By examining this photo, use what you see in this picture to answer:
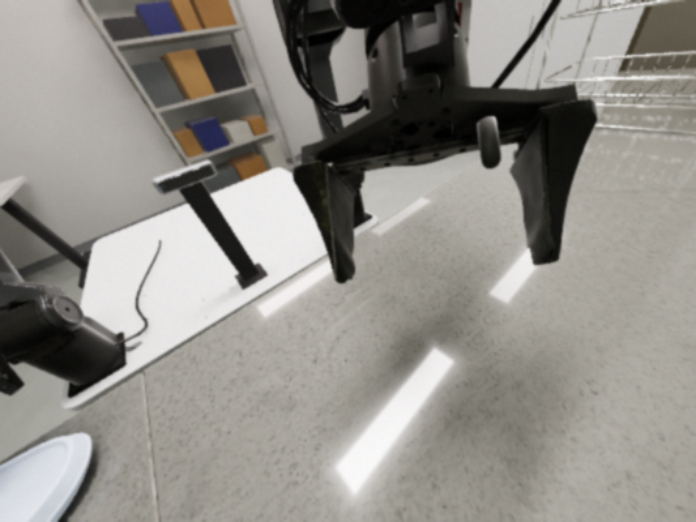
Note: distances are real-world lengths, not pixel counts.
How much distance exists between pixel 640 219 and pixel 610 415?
1.034ft

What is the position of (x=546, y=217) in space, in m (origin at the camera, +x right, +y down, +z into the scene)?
(0.094, -0.021, 0.107)

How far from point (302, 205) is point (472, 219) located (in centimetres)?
53.8

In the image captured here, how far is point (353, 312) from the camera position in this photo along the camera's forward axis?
1.041 ft

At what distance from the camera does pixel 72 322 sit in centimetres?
41.0

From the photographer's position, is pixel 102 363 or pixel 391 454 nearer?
pixel 391 454

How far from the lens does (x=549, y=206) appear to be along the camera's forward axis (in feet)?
0.351

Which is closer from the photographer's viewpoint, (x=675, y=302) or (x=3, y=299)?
(x=675, y=302)

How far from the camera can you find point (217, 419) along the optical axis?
260 mm

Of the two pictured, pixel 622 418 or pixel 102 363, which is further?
pixel 102 363

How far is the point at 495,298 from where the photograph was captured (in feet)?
0.928

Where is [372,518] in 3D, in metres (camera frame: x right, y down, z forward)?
(0.020, 0.186, 0.177)

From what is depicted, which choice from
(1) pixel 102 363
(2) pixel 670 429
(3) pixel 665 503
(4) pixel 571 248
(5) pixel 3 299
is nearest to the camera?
(3) pixel 665 503

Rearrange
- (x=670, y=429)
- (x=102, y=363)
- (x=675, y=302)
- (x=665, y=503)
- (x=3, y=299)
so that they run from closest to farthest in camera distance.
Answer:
(x=665, y=503), (x=670, y=429), (x=675, y=302), (x=3, y=299), (x=102, y=363)

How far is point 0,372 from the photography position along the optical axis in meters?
0.245

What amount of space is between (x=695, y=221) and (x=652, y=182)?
0.118m

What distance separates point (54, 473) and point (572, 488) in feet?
1.377

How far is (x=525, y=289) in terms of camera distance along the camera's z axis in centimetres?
28.2

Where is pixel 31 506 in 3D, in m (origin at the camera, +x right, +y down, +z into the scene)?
(-0.251, 0.198, 0.225)

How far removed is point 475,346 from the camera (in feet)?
0.811

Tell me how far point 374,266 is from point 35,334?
483 mm

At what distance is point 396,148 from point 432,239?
25.7 cm

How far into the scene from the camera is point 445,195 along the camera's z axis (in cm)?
47.8
